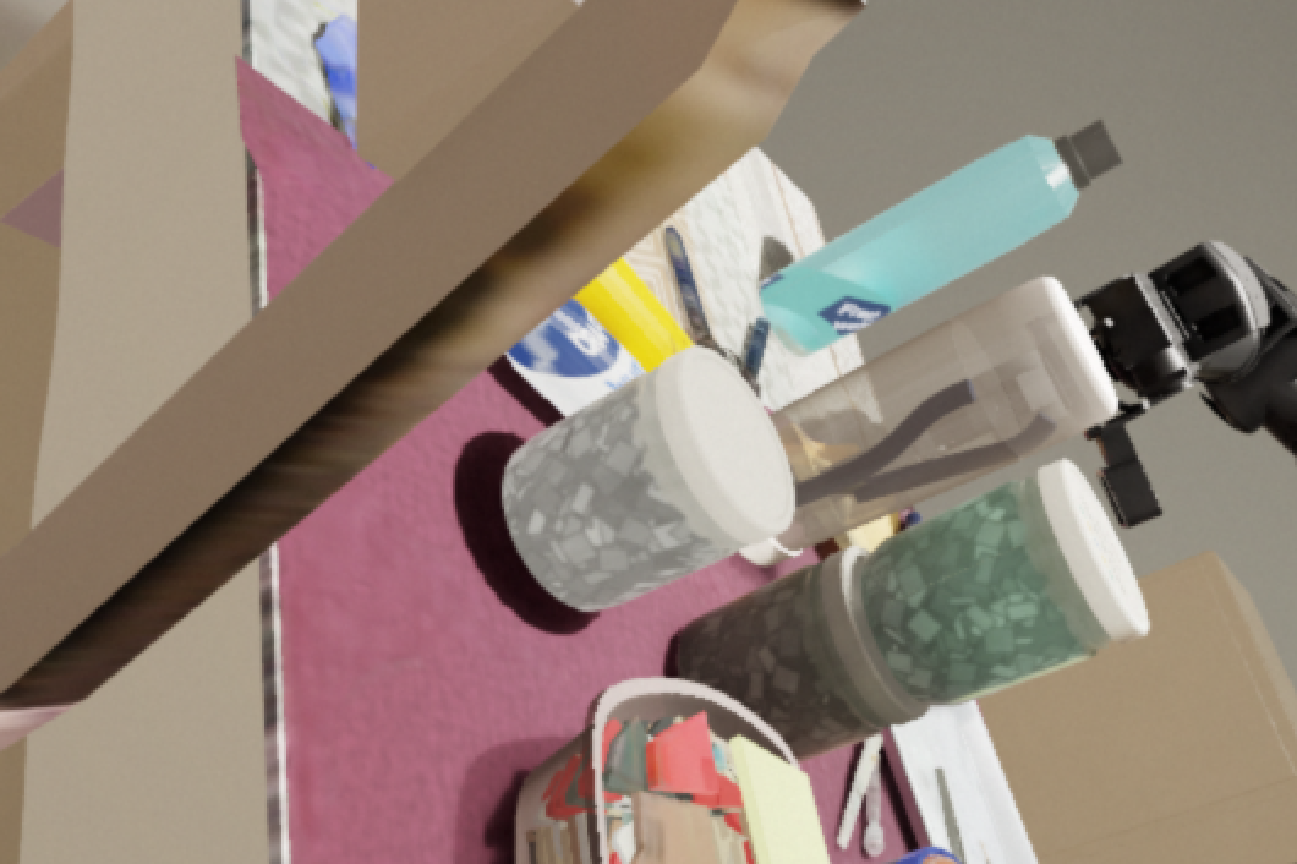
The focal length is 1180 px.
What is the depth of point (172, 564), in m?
0.332
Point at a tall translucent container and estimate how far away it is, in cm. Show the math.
Position in the image: (889, 461)
Endpoints: (821, 386), (884, 516)
Size in pixels = √((884 - 821)² + (516 - 386)²) = 144 px
Actual size ≈ 9.5 cm
Distance = focal length × actual size / size in pixels = 1180 × 9.5 / 144 = 77.8 cm
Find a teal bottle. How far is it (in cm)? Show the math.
Position in the image: (906, 268)
Endpoints: (904, 201), (948, 283)
Size in pixels = √((948 - 904)² + (283 - 201)²) = 93 px
Actual size ≈ 8.2 cm
Distance = focal length × actual size / size in pixels = 1180 × 8.2 / 93 = 104.0 cm
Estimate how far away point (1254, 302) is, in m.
0.893
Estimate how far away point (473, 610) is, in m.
0.534
